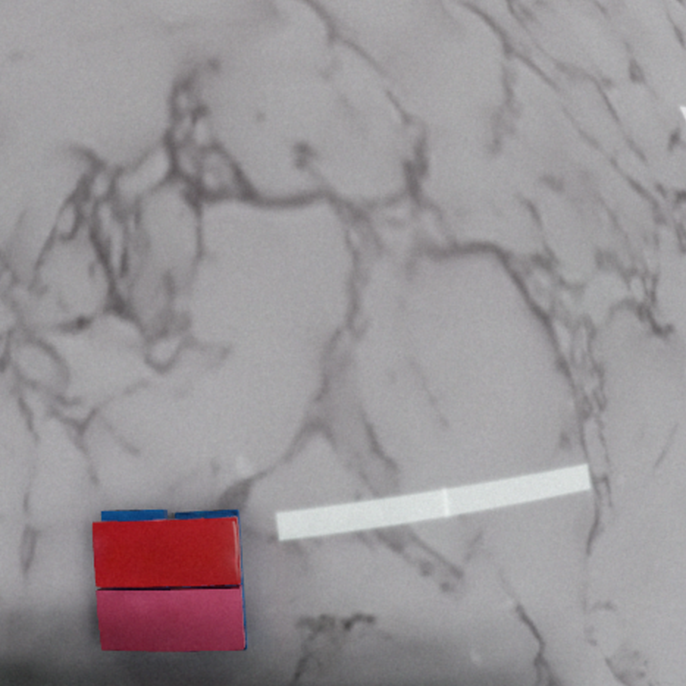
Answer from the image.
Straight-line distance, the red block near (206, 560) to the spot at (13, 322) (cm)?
10.5 centimeters

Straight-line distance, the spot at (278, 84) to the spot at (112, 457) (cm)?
15.2 centimeters

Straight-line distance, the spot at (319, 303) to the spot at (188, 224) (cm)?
5.3 centimeters

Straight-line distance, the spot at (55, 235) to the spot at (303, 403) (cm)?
10.7 centimeters

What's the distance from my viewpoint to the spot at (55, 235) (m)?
0.180 meters

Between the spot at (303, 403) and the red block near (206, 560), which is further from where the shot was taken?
the spot at (303, 403)

